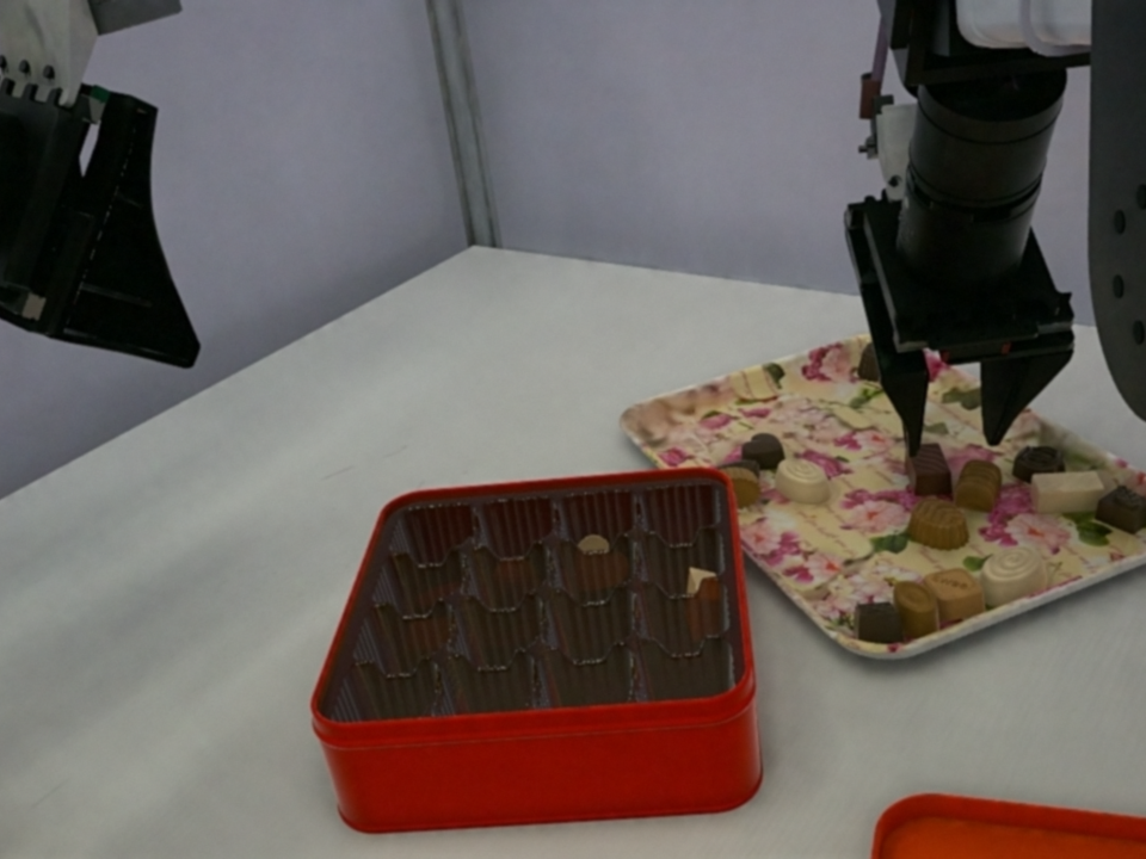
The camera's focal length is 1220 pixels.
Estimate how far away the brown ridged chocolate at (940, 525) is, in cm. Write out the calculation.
Actual span ~ 3.1 cm
Edges: (910, 517), (969, 533)
Span in the image = sqrt((969 - 910)**2 + (533 - 517)**2) = 61 px
Depth = focal length * actual span / span in the image = 1220 * 3.1 / 61 = 62.0 cm
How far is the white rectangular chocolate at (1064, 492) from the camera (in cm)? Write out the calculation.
Actual span ~ 3.8 cm
Edges: (1030, 494), (1104, 491)
Span in the image = sqrt((1104 - 1030)**2 + (494 - 491)**2) = 74 px
Depth = focal length * actual span / span in the image = 1220 * 3.8 / 74 = 62.6 cm
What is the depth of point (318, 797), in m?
0.540
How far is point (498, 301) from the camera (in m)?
1.036
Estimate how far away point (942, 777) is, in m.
0.507
